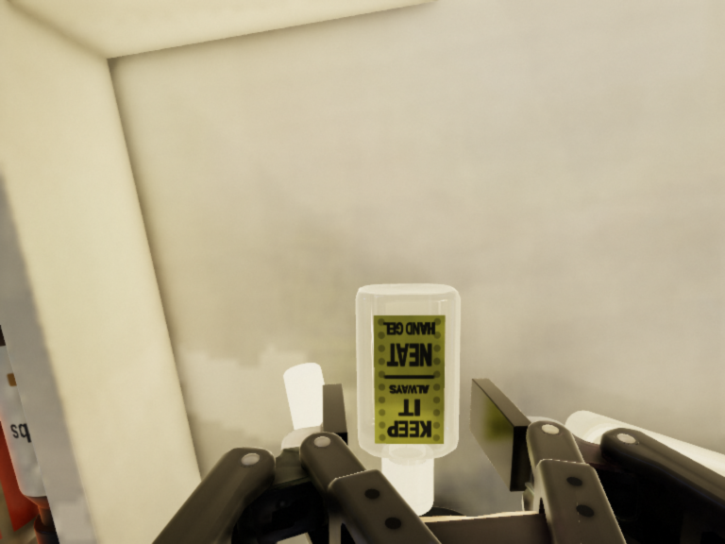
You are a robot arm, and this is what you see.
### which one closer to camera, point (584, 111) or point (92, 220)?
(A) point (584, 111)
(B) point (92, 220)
(B)

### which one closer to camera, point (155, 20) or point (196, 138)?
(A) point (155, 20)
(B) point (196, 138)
(A)

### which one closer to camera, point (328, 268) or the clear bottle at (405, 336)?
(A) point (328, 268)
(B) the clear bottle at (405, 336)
(B)

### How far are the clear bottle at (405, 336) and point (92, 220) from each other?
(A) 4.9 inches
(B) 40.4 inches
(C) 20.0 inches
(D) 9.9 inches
(A)

